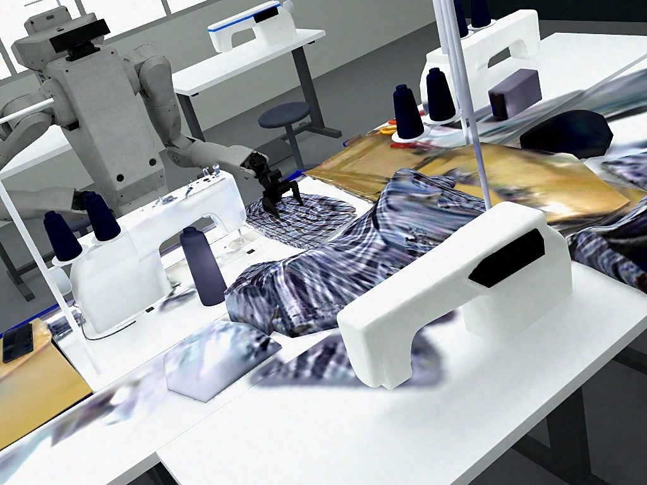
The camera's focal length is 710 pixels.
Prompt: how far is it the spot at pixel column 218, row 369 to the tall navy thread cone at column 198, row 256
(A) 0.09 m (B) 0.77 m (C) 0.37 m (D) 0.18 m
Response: (C)

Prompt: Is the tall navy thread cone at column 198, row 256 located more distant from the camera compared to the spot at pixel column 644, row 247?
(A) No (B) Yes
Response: (B)

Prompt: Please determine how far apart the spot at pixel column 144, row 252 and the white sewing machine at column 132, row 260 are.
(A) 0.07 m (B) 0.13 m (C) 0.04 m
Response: (C)

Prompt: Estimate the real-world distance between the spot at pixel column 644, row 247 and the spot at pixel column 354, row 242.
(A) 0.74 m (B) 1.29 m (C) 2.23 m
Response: (A)

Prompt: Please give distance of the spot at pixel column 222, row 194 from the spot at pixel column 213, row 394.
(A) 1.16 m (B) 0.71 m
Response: (B)

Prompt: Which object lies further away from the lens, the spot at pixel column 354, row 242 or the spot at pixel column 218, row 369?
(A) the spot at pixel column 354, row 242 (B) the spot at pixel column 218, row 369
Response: (A)

